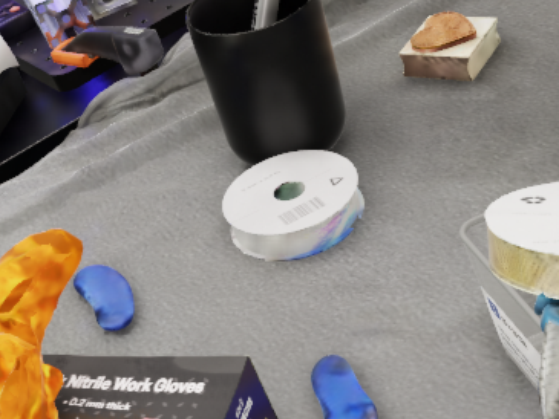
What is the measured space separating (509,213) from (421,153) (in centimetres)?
22.8

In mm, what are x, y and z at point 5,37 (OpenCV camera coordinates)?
(-224, -140, 973)

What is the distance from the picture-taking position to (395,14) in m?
0.864

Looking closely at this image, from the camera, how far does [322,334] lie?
24.30 inches

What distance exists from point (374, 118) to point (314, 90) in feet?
0.239

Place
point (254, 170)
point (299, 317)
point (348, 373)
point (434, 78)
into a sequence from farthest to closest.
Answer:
point (434, 78) > point (254, 170) > point (299, 317) > point (348, 373)

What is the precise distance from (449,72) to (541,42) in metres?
0.070

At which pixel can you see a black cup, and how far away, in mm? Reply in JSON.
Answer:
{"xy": [302, 104], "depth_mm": 714}

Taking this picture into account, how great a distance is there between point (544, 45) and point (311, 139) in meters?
0.184

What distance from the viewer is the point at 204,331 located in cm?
64.4

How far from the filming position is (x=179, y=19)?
0.951 m

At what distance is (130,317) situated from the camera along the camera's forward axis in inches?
26.02

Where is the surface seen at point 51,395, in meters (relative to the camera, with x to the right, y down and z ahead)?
(-0.101, 0.082, 0.518)

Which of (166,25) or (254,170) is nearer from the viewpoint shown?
(254,170)

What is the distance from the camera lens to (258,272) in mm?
674

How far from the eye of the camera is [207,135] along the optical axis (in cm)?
81.0

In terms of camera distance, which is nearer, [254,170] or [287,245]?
[287,245]

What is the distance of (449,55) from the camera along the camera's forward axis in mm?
776

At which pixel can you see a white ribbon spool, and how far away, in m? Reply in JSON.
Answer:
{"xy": [284, 219], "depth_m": 0.674}
